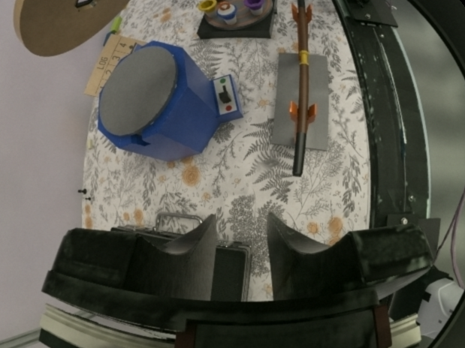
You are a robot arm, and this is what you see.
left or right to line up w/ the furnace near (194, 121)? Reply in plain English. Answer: The answer is left.
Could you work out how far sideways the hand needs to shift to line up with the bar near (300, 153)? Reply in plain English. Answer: About 7.0 cm to the right, I think.
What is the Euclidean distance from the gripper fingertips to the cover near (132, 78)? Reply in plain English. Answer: 28.4 cm, roughly.
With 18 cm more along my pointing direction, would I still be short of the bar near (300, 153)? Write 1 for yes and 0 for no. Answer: 0
